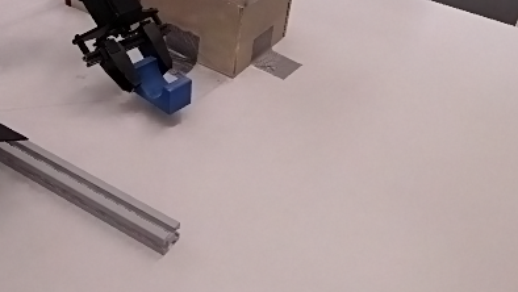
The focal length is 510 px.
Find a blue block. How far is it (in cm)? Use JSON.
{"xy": [146, 67], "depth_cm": 50.9}
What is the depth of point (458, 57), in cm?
69.5
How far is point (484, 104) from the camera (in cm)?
61.0
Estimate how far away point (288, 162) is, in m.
0.488
